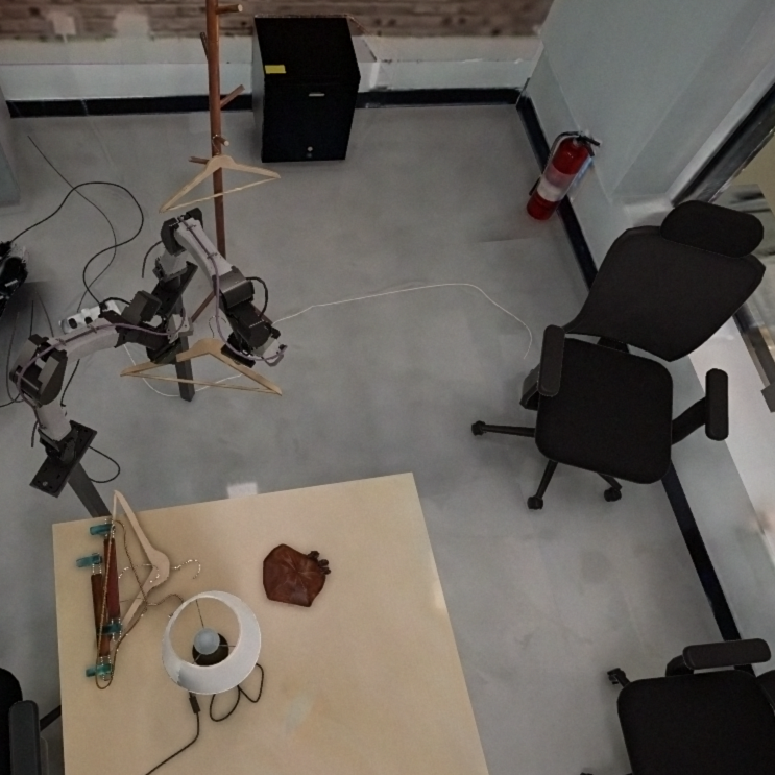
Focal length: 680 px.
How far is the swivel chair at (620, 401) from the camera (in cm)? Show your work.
Physical size ≈ 122.7 cm
Edge pixels: (535, 510), (761, 224)
Apparent size = √((761 − 535)² + (510 − 224)²) = 365 px
Distance from the camera = focal length × physical size / apparent size = 680 × 122.7 / 365 = 228.6 cm
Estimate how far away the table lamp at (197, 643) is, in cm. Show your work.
Physical size ≈ 21.3 cm
Edge pixels: (161, 643), (260, 643)
Apparent size = 260 − 161 = 99 px
Distance from the camera = focal length × physical size / apparent size = 680 × 21.3 / 99 = 146.3 cm
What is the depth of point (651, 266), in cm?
217.4
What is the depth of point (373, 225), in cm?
319.2
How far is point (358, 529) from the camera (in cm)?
185.3
